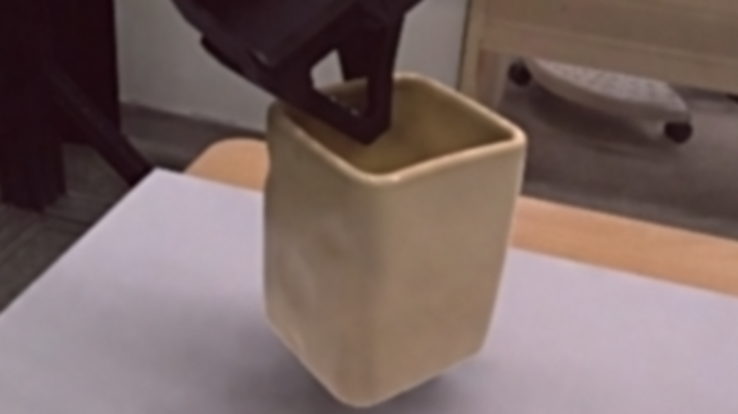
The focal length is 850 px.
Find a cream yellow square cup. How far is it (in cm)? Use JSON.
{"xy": [343, 248], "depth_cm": 29.9}
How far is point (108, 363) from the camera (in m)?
0.394
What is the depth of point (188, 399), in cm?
38.0
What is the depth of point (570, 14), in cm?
149.5
